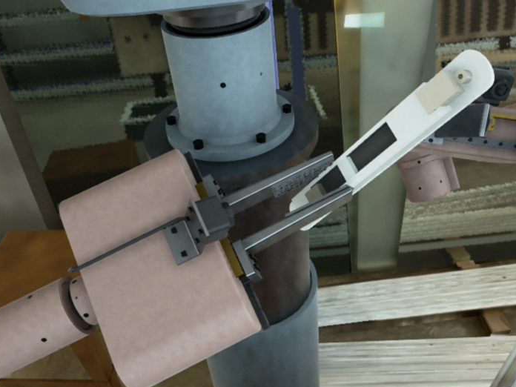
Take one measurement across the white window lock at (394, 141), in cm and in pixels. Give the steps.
True size ≈ 2.8 cm
Opposite edges: (378, 122), (404, 154)
Apparent size = √((404 − 378)² + (154 − 122)²) = 41 px
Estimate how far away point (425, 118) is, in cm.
30.8
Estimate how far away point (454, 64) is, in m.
0.303
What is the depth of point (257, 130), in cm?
49.1
